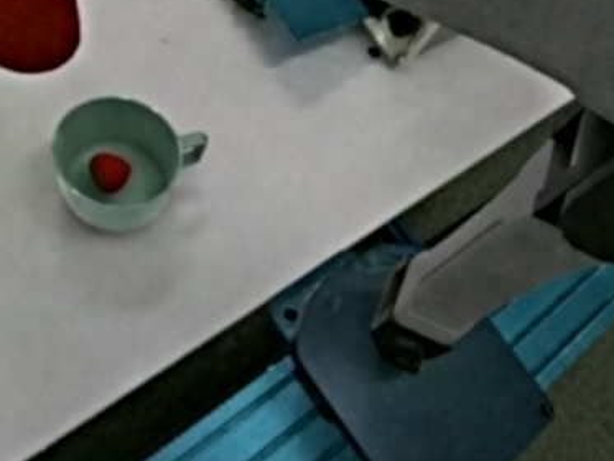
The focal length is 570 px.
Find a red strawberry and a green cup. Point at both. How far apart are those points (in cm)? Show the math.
Red strawberry: pixel (107, 175), depth ≈ 59.2 cm
Green cup: pixel (132, 208), depth ≈ 54.9 cm
Difference in the image plane ≈ 5.3 cm
Depth difference = 59.2 - 54.9 = 4.3 cm
Total distance = √(difference in the image plane² + depth difference²) = √(5.3² + 4.3²) = 6.8 cm
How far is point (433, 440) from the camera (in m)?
0.555
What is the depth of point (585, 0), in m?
0.201
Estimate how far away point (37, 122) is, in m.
0.635
